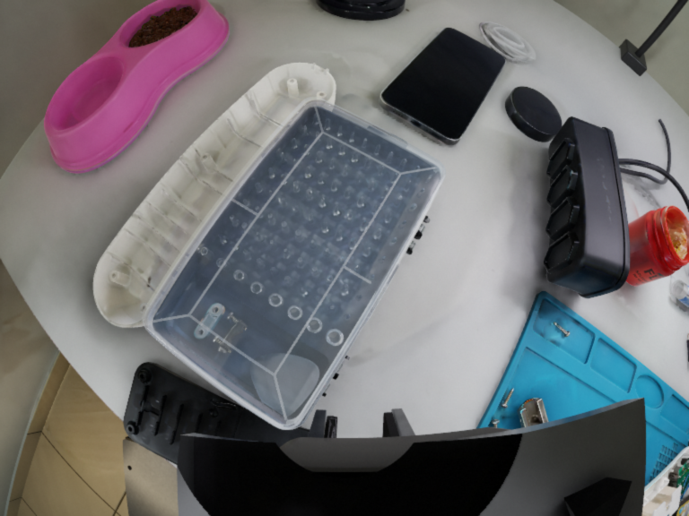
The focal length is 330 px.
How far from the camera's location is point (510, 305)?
0.200 m

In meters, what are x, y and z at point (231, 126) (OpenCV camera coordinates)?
(-0.080, -0.094, 0.211)

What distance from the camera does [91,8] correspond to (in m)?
0.374

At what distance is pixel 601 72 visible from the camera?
289 millimetres

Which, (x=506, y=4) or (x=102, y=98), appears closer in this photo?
(x=102, y=98)

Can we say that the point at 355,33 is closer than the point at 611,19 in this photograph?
Yes

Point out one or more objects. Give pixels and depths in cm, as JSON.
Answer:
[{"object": "white coiled cable", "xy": [510, 41], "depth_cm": 26.6}, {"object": "black smartphone", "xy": [454, 89], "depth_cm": 23.7}, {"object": "clear lidded case", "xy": [250, 305], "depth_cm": 13.7}, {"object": "black plastic housing", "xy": [589, 186], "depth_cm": 17.0}, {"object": "pink double bowl", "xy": [132, 86], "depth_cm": 20.2}, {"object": "black round cap", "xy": [521, 100], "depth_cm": 23.8}]

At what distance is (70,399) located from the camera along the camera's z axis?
80.6 cm

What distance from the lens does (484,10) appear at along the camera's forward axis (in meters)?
0.296

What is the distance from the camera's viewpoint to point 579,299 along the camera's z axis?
20.4 centimetres

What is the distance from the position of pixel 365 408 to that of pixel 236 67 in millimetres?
286

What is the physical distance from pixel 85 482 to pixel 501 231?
1441mm

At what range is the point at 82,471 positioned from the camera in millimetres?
734

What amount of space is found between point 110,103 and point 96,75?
3.46 inches

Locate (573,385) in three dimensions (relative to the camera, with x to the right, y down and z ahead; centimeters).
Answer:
(16.5, 9.2, 18.3)

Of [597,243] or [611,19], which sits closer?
[597,243]

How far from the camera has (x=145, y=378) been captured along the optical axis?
167 millimetres

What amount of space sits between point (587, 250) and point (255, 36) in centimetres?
32.7
